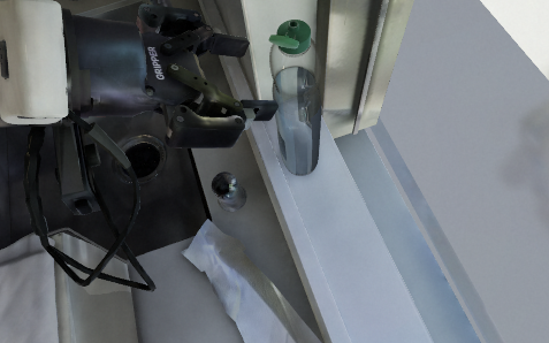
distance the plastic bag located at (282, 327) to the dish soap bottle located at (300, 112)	27.1 cm
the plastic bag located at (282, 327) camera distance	48.4 cm
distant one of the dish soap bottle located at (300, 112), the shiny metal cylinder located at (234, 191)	The shiny metal cylinder
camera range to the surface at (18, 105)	21.7 cm
